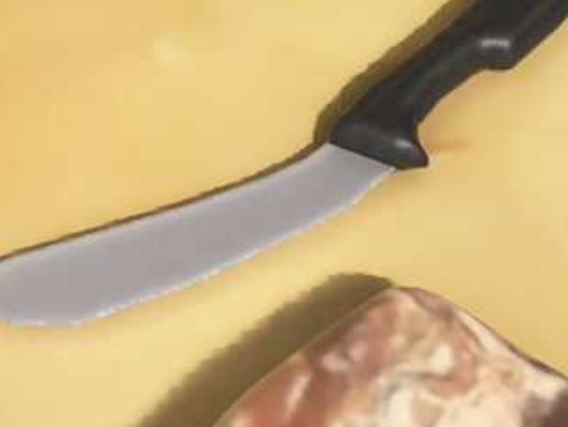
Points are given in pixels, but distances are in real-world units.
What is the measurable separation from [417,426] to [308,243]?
0.10m

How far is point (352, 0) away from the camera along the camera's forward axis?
0.96 m

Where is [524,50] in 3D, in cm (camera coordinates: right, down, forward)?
(8.3, -5.6, 93.5)

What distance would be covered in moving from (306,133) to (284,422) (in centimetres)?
14.0

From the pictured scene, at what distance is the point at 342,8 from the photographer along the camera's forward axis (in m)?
0.95

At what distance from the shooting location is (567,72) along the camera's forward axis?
0.95 meters

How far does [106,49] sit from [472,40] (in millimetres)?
127

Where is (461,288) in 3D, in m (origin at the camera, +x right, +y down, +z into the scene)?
(0.060, 0.025, 0.907)

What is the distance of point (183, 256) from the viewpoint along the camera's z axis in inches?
35.17

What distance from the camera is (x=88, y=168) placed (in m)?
0.92

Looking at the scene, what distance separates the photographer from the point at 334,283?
2.969 ft

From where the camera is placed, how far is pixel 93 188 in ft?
3.00

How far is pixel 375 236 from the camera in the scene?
914mm

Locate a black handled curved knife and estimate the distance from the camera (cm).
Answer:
[390, 131], 90.9 cm
